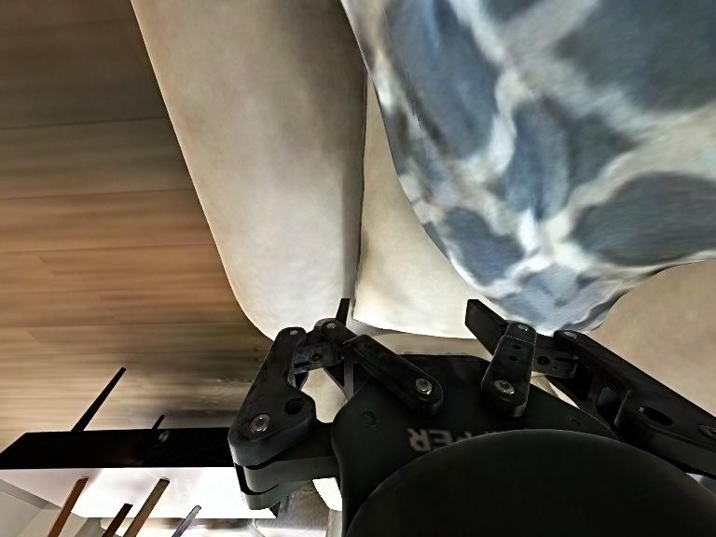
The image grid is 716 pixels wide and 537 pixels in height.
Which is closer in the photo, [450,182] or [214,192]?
[450,182]

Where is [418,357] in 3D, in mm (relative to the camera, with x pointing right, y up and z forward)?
(26, -39, 90)

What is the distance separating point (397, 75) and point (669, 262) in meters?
0.251

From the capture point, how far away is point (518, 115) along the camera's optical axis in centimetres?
12.7

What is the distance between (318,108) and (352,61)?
64 millimetres

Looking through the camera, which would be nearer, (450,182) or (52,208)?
(450,182)

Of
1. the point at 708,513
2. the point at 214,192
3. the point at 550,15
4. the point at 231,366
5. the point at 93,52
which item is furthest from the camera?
the point at 231,366

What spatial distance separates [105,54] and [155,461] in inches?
47.86

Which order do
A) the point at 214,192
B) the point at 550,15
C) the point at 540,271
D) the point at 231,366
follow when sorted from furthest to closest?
the point at 231,366 > the point at 214,192 > the point at 540,271 > the point at 550,15

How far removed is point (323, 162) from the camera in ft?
0.835

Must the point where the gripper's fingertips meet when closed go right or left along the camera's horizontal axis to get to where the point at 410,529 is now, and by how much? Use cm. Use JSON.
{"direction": "left", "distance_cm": 3.0}

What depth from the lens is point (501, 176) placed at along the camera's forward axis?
0.127m

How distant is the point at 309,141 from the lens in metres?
0.235

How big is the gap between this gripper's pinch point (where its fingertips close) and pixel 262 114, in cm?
23.3

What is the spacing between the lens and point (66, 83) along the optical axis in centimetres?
55.7

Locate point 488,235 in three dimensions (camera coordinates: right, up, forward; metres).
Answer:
(0.096, 0.024, 0.153)

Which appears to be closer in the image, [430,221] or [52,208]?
[430,221]

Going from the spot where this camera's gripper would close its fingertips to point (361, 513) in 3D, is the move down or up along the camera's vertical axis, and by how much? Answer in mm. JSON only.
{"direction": "down", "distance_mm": 18}

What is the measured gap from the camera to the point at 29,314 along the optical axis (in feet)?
3.131

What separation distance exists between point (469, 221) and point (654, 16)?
0.113 m

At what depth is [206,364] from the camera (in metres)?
1.090

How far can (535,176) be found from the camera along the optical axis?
13.6 cm

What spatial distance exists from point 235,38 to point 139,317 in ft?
4.092

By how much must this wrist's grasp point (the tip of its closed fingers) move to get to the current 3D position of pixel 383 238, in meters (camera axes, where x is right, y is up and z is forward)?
(-0.006, 0.066, 0.089)

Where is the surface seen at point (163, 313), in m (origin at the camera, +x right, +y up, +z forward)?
(-0.875, -0.204, 0.933)

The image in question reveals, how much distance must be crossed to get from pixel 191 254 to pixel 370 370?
962 mm

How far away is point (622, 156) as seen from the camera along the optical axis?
0.130 metres
